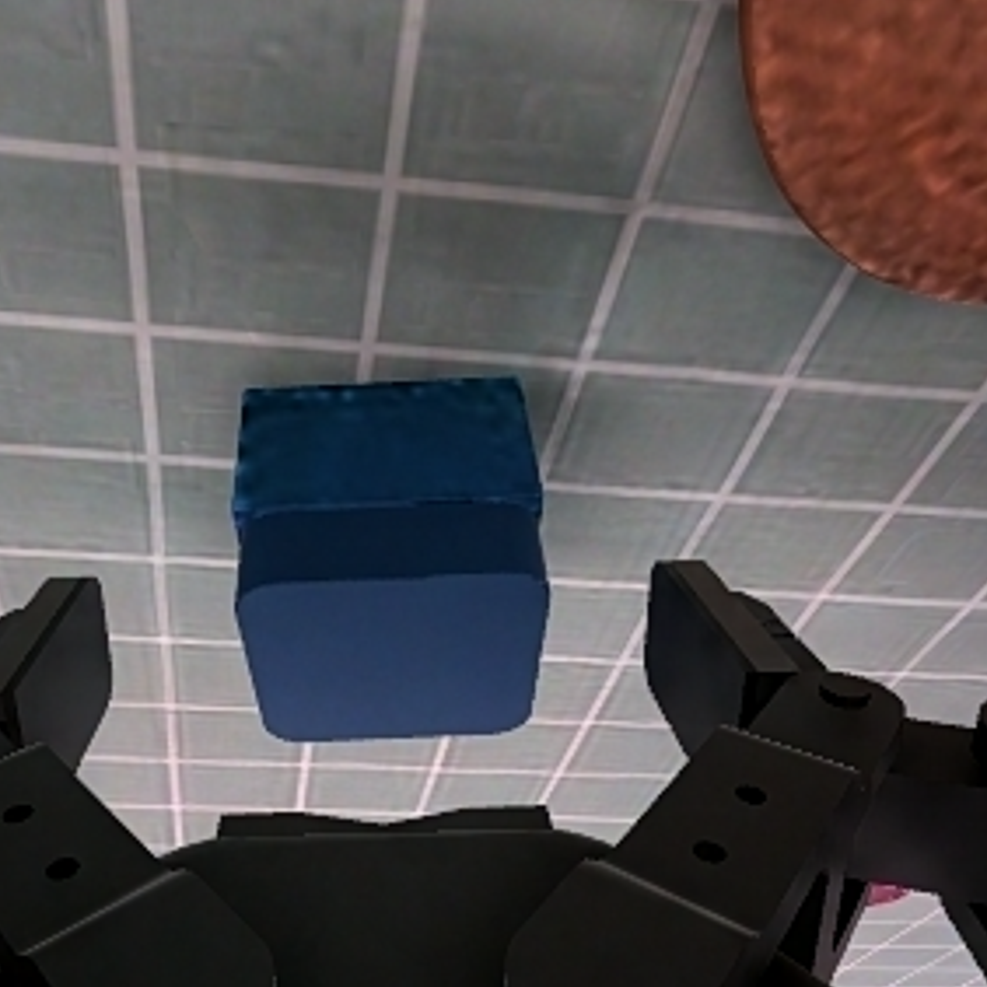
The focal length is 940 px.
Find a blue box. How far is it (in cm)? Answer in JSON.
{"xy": [337, 484], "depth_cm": 19.1}
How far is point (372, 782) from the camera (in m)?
0.36
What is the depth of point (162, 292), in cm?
19.3
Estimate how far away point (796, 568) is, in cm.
26.8
